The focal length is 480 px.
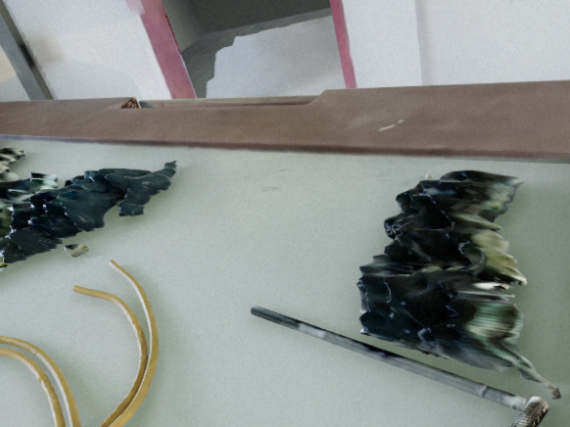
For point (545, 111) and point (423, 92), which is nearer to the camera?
point (545, 111)

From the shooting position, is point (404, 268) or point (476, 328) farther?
point (404, 268)

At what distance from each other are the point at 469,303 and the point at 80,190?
0.782 feet

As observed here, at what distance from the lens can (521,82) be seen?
12.05 inches

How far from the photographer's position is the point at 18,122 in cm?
53.2

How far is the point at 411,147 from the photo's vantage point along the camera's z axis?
10.69 inches

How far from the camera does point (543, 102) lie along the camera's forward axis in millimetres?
278

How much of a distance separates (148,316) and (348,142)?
0.517ft

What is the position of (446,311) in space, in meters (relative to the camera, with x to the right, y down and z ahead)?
(0.051, 0.031, 0.153)

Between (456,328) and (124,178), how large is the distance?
22.6 centimetres

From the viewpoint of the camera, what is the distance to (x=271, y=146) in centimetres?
32.3

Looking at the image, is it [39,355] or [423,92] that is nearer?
[39,355]

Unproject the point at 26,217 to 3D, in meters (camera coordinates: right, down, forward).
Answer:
(-0.158, 0.003, 0.293)

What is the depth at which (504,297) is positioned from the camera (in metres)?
0.169

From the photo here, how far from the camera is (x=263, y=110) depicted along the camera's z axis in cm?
37.7

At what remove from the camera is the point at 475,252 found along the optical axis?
0.178 metres

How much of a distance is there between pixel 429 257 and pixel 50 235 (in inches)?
8.54
